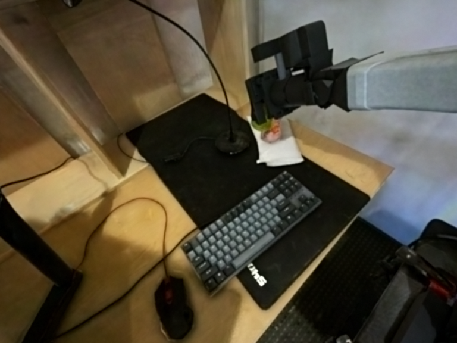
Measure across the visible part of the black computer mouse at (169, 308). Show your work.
Real size ~ 6.3 cm
Edge pixels: (157, 312), (187, 304)
Size in the image = sqrt((187 - 157)**2 + (312 - 304)**2) = 31 px
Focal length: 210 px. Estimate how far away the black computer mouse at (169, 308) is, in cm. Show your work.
Distance from the camera = focal length * real size / size in the image = 210 * 6.3 / 31 = 42.7 cm
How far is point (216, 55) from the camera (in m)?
0.880
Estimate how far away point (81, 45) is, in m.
0.636
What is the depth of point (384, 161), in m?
0.979
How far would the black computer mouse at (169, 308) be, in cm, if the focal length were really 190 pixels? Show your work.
Distance from the camera = focal length * real size / size in the image = 190 * 6.3 / 31 = 38.6 cm
